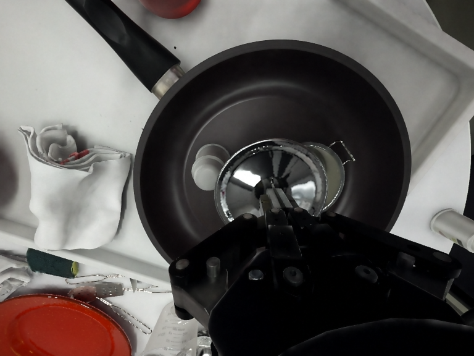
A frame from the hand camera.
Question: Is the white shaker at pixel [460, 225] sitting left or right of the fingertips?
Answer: Pretty sure it's right.

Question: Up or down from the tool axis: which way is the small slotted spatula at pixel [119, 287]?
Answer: It's down in the gripper's frame.

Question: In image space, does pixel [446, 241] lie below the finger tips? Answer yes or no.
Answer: Yes.

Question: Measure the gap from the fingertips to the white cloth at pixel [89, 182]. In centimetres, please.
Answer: Something like 21.5 cm.

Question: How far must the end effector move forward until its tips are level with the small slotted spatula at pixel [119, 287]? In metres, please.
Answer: Estimated 0.108 m.

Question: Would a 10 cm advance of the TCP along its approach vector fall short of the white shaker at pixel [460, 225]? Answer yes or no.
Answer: no

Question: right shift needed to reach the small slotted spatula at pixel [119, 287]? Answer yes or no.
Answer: no

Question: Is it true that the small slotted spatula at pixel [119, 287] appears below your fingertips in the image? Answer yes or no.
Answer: Yes.

